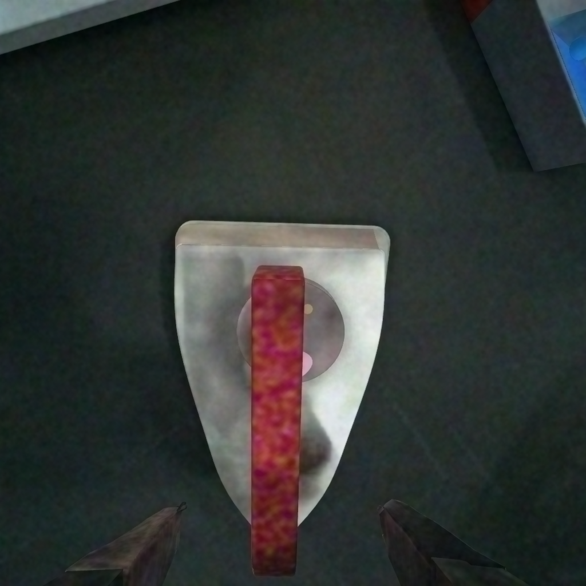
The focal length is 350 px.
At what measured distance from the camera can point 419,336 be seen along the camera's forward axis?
146 millimetres

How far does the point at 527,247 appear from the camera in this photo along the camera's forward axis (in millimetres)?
139

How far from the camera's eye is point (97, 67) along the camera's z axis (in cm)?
12.5

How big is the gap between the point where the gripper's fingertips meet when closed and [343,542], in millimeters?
93

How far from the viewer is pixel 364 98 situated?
12.7 cm

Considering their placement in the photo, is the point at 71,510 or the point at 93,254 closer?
the point at 93,254

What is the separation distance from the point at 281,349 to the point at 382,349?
89 mm

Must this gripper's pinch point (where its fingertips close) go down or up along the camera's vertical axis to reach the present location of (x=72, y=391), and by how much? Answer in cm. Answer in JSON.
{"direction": "up", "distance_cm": 1.9}

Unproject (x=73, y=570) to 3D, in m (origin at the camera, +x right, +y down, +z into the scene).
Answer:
(-0.043, 0.054, 0.069)

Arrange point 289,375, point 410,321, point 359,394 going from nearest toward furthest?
point 289,375 → point 359,394 → point 410,321

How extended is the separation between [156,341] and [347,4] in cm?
14.2

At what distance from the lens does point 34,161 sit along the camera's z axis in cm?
13.1

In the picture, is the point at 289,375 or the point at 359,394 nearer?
the point at 289,375

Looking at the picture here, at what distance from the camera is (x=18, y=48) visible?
10.4cm

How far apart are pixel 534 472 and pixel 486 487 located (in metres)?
0.022

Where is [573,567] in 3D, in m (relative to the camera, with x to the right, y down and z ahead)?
(0.135, 0.132, 0.170)

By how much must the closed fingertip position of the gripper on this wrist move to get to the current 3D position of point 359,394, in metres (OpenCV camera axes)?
(0.026, -0.025, 0.026)

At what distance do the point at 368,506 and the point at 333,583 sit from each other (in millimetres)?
46

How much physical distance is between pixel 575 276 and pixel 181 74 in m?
0.168

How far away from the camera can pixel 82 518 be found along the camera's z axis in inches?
6.41

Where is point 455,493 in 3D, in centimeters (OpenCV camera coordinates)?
(7.4, 9.1, 16.1)

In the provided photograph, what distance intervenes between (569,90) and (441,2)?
54 mm

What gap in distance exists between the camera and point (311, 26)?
0.122 metres

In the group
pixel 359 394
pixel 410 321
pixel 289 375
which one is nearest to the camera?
pixel 289 375

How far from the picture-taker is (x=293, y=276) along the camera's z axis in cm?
6.7

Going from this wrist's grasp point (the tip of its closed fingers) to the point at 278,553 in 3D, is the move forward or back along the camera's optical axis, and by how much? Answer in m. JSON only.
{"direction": "back", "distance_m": 0.021}
